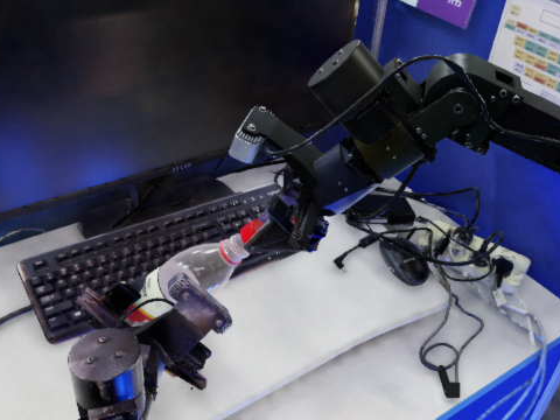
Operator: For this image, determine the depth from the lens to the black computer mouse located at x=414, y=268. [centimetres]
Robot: Approximately 94.0 centimeters
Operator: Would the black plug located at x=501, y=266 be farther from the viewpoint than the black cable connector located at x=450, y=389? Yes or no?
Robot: Yes
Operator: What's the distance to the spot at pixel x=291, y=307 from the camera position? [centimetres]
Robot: Approximately 90.1 centimeters
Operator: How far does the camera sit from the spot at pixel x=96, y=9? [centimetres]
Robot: Approximately 71.8 centimeters
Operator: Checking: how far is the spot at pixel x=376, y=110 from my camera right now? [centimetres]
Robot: Approximately 50.9 centimeters
